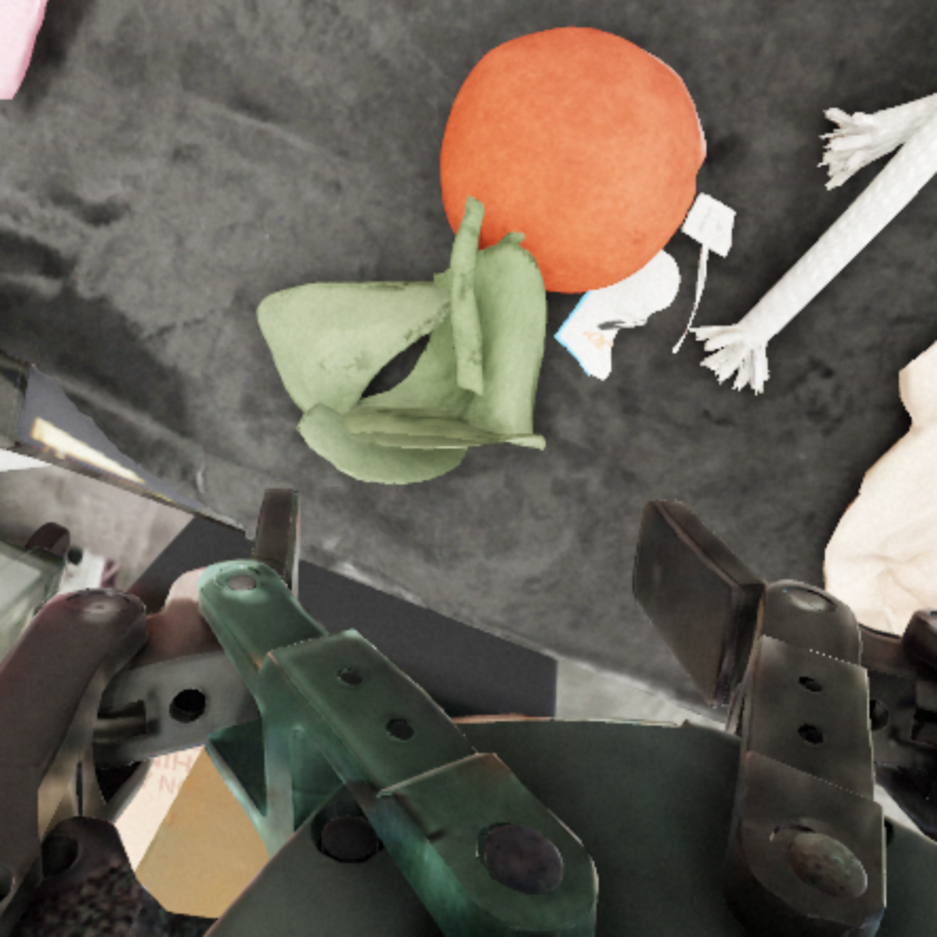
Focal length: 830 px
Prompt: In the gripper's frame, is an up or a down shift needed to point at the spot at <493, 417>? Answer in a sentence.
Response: Move down.

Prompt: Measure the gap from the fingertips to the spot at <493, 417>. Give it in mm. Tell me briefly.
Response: 133 mm away.

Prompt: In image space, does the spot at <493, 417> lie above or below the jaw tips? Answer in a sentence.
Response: The spot at <493, 417> appears above the jaw tips in the photo.

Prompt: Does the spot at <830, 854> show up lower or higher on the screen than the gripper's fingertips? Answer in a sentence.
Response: The spot at <830, 854> is lower in the photo.

